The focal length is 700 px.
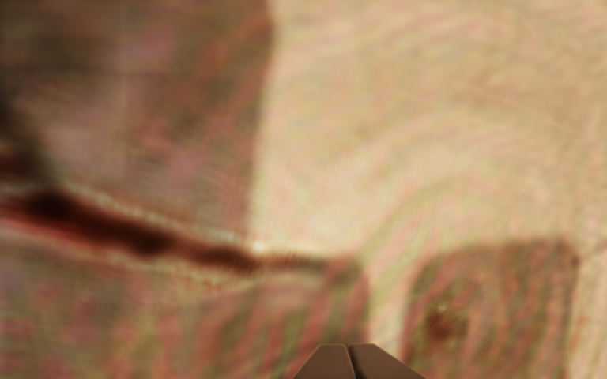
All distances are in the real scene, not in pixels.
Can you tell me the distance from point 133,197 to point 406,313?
0.190ft

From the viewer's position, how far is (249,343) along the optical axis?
0.378 ft

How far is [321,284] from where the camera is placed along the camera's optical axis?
0.119 m

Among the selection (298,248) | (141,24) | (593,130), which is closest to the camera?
(141,24)

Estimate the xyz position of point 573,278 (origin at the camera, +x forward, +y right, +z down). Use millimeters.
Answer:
(151, 59, 19)

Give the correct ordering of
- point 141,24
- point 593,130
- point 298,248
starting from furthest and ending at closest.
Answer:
point 593,130
point 298,248
point 141,24

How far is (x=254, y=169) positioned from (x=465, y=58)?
0.142ft

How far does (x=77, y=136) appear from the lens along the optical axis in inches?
3.68

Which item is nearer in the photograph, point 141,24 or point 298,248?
point 141,24

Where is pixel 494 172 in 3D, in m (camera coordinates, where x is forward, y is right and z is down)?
(0.132, 0.036, -0.003)

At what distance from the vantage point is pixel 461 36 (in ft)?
0.394

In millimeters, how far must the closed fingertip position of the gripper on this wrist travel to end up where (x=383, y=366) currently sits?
16

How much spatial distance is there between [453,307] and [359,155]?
0.040 meters

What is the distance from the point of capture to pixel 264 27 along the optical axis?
10.2 centimetres

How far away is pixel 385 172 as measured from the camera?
119 mm

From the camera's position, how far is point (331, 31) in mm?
108

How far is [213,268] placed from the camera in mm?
108

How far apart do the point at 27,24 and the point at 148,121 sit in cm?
2.0

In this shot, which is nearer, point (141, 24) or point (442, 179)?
point (141, 24)

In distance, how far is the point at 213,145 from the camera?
4.06 inches

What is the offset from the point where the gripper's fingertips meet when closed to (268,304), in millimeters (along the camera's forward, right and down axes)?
(9, -12, -10)

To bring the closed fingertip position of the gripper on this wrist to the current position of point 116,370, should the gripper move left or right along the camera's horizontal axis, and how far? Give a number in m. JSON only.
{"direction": "left", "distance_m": 0.034}

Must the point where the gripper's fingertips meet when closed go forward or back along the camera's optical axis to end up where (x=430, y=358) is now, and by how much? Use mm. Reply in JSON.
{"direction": "forward", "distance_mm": 30}

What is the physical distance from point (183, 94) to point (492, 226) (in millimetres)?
68

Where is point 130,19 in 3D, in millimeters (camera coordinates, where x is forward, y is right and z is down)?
(93, -23, -23)
